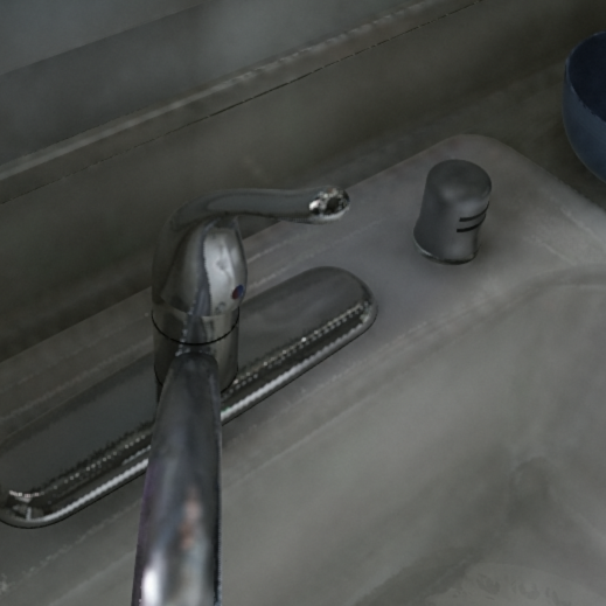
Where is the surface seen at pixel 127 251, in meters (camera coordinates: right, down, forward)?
(-0.110, -0.032, 0.591)

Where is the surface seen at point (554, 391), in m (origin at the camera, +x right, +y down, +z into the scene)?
(0.182, 0.064, 0.685)

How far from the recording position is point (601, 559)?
68.6 centimetres

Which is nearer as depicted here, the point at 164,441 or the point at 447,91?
the point at 164,441

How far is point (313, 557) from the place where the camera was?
60.5 centimetres

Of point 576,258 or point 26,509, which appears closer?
point 26,509

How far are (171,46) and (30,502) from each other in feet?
0.875

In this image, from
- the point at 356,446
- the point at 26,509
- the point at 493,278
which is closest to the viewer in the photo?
the point at 26,509

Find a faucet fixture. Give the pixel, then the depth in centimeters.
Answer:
(204, 265), 43.5 centimeters

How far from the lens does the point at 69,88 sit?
1.692ft

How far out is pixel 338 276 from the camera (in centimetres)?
58.2

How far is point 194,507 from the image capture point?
31.8 cm

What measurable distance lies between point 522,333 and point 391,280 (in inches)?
4.01

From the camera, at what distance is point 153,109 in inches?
22.22

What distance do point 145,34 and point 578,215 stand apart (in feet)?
1.023

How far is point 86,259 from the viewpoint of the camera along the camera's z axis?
22.46 inches

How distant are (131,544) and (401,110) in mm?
381

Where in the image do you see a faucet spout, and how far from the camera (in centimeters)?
(192, 550), 30.0 centimeters

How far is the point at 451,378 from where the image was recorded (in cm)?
60.1

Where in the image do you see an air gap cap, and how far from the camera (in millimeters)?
(454,187), 584 millimeters
